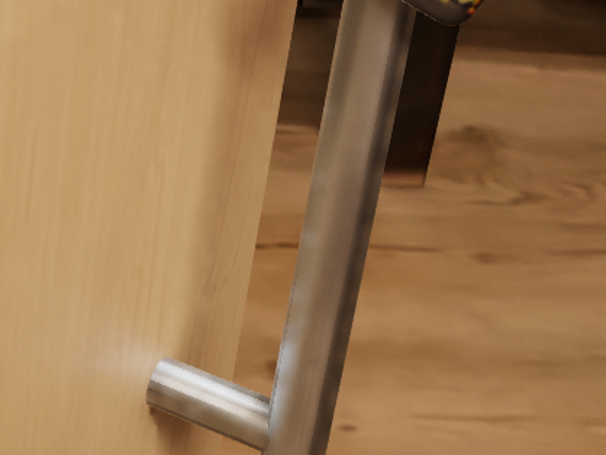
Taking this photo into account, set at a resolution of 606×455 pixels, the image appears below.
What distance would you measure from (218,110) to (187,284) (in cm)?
3.6

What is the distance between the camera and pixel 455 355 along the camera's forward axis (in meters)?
1.224

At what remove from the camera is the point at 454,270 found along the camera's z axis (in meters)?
1.298

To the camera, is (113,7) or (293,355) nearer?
(113,7)

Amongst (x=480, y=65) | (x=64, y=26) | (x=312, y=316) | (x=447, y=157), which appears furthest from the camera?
(x=480, y=65)

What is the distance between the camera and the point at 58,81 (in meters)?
0.298

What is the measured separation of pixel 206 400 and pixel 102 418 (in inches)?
0.90

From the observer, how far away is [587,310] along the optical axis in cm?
128.4

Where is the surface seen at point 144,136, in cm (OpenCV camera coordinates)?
(-2.5, -1.4, 33.8)

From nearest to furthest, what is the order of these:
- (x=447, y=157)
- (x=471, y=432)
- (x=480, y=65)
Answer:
1. (x=471, y=432)
2. (x=447, y=157)
3. (x=480, y=65)

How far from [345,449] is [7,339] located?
833 mm

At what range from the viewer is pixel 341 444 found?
1141mm

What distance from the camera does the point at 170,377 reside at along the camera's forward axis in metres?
0.384

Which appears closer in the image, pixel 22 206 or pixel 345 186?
pixel 22 206

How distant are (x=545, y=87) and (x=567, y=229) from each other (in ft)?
0.607

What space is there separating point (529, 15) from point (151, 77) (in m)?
1.296

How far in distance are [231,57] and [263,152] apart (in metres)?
0.040

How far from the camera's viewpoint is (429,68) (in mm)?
1318

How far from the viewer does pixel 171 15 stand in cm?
33.1

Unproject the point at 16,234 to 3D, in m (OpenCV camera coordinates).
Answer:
(-0.041, 0.001, 0.303)

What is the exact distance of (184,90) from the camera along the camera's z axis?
0.348m

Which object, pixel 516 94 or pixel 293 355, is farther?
pixel 516 94

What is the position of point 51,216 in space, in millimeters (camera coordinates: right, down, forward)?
(-37, -2, 313)
